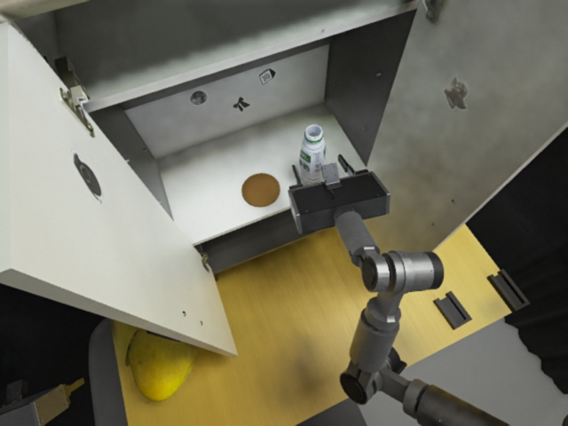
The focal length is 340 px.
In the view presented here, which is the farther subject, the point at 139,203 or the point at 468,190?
the point at 468,190

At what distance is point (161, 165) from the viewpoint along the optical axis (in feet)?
2.923

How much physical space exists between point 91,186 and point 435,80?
46.6cm

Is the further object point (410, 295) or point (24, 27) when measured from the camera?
point (410, 295)

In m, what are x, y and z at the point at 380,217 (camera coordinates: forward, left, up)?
(0.844, -0.241, -0.012)

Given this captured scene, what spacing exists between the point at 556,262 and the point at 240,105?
128.2 cm

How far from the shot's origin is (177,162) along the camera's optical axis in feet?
2.930

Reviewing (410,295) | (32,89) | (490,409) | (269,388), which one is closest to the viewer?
(32,89)

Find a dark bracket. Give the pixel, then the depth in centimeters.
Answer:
(459, 315), 97.4 centimeters

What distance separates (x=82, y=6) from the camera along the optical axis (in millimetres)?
499

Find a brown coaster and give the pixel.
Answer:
(263, 193)

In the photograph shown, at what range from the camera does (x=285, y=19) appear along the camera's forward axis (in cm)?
46.9

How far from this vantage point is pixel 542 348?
149.3cm

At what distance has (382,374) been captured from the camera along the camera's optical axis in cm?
60.4

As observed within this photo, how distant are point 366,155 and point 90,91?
0.608 meters

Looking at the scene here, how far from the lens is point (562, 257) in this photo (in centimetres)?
123.0

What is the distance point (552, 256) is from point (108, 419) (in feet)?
6.642

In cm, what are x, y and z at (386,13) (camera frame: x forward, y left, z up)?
(47.7, -14.5, 28.2)

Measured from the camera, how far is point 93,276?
0.271m
